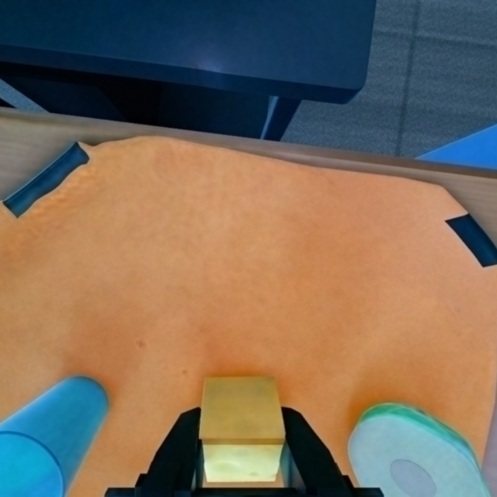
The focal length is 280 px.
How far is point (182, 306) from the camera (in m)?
0.16
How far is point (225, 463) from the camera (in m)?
0.14
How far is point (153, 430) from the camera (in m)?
0.16
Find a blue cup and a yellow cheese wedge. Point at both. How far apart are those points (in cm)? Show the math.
Blue cup: at (14, 452), depth ≈ 13.0 cm
Yellow cheese wedge: at (246, 438), depth ≈ 11.8 cm
Gap in the image plane ≈ 10.7 cm
Depth gap = 13.0 - 11.8 = 1.2 cm
Total distance = √(gap in the image plane² + depth gap²) = √(10.7² + 1.2²) = 10.8 cm
